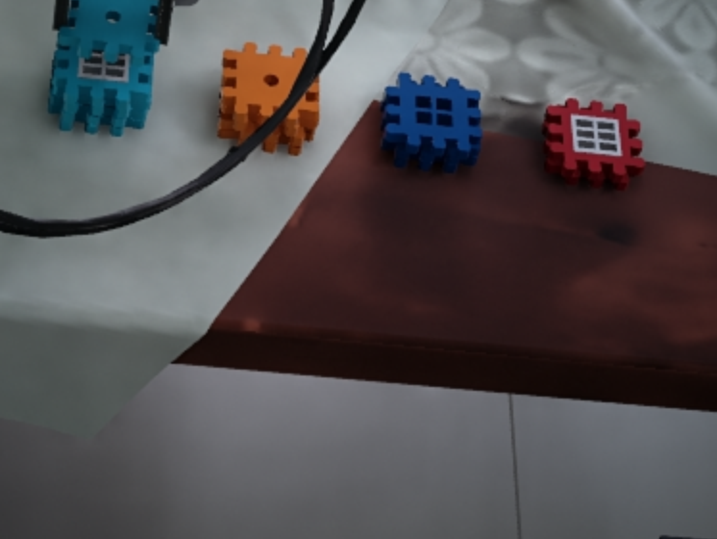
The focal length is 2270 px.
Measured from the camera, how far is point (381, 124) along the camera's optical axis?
1139 mm

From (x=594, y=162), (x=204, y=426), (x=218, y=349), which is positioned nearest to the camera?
(x=218, y=349)

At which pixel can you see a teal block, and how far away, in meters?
(137, 10), 1.089 meters

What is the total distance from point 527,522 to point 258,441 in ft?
0.816

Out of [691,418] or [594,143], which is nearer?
[594,143]

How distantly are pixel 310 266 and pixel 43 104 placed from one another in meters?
0.158

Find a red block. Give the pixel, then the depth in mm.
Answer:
(610, 131), 1148 mm

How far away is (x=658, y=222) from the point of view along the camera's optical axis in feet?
3.725

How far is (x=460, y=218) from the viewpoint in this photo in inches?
43.89

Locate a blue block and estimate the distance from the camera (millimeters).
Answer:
(416,95), 1133 millimeters

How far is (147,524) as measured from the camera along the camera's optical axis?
76.52 inches

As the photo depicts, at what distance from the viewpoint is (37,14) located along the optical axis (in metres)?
1.149

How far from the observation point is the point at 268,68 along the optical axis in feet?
3.668

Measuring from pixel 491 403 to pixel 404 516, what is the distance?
15.5 centimetres

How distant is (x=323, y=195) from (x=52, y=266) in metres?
0.142

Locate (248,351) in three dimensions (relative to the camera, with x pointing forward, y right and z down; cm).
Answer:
(106.4, -5.1, 3.8)

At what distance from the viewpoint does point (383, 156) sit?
1.131 metres

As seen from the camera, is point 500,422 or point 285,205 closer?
point 285,205

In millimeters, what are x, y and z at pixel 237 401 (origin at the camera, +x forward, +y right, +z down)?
(2038, -109, 119)

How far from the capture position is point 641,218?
1135 millimetres
